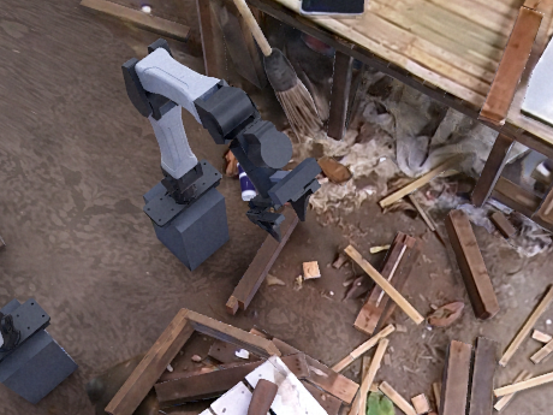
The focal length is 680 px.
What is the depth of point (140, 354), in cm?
173.0
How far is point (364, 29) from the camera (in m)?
1.544
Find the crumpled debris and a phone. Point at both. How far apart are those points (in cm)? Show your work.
Crumpled debris: at (364, 120), depth ≈ 198.5 cm
Phone: at (339, 6), depth ≈ 155.4 cm
Gap in the image plane ≈ 19.0 cm
Depth gap = 198.5 - 155.4 = 43.1 cm
Straight-line distance = √(gap in the image plane² + depth gap²) = √(19.0² + 43.1²) = 47.1 cm
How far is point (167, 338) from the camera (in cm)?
168.8
